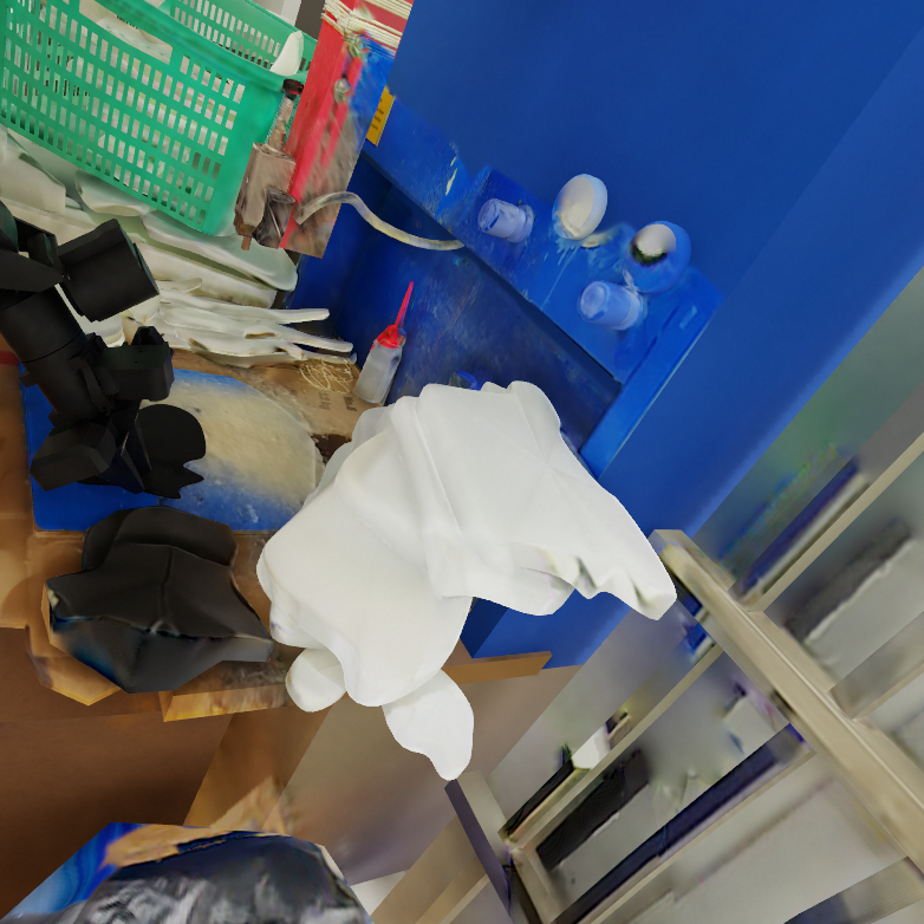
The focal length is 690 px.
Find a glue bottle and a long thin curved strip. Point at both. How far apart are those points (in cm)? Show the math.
Glue bottle: at (384, 353), depth ≈ 97.3 cm
Long thin curved strip: at (412, 240), depth ≈ 72.7 cm
Gap in the image plane ≈ 8.0 cm
Depth gap = 97.3 - 72.7 = 24.6 cm
Straight-line distance = √(gap in the image plane² + depth gap²) = √(8.0² + 24.6²) = 25.9 cm
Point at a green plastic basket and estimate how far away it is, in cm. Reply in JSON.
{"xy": [171, 124], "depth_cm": 87.9}
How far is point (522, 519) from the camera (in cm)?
50.3
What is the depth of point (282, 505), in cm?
74.9
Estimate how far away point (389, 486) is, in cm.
54.8
